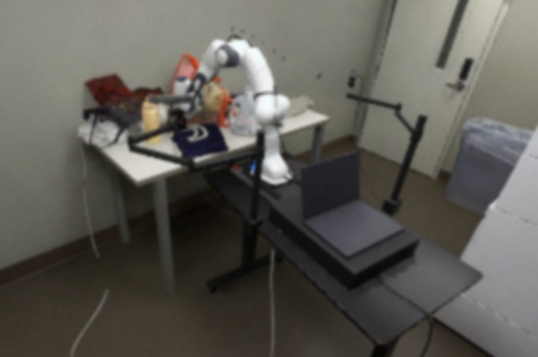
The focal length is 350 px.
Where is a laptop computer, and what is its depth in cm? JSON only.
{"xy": [323, 204], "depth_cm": 142.1}
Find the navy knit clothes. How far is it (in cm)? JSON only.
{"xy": [201, 142], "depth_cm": 192.9}
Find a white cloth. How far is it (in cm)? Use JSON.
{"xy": [99, 137], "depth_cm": 203.2}
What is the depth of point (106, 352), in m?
1.93
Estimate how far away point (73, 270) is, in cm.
243.1
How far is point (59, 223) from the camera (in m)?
2.36
